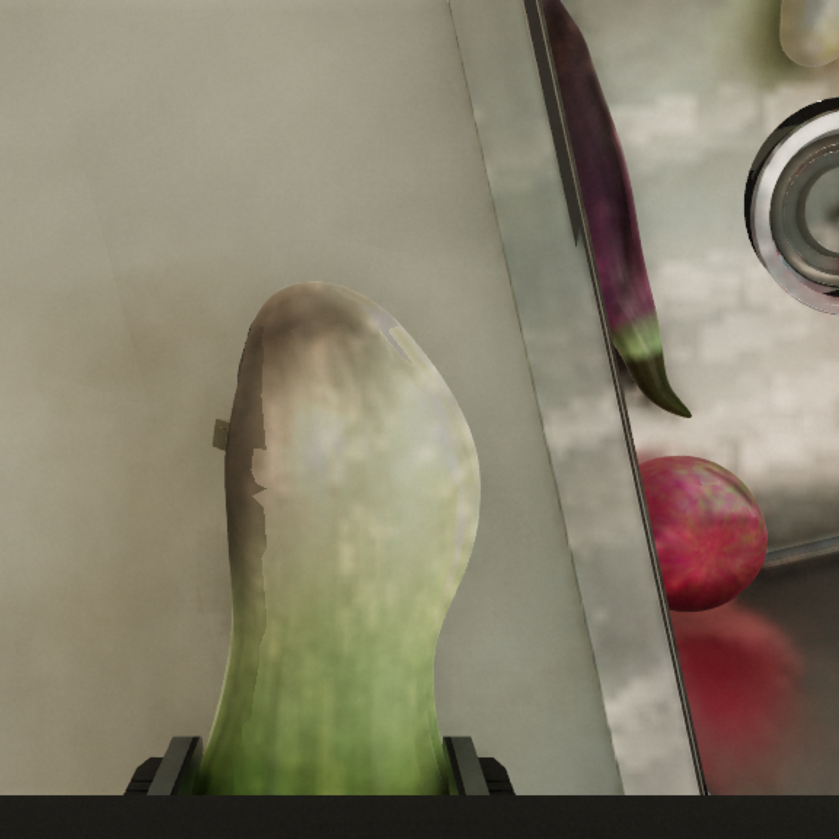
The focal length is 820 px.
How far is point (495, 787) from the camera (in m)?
0.184
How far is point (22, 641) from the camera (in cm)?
25.6
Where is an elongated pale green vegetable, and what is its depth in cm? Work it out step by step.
Position in the image: (354, 686)
Endpoints: (227, 536), (471, 550)
Apparent size = √((471 - 227)² + (550 - 536)²) = 244 px
Actual size ≈ 5.4 cm
Distance = focal length · actual size / apparent size = 820 · 5.4 / 244 = 18.1 cm
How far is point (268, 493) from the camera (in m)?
0.170
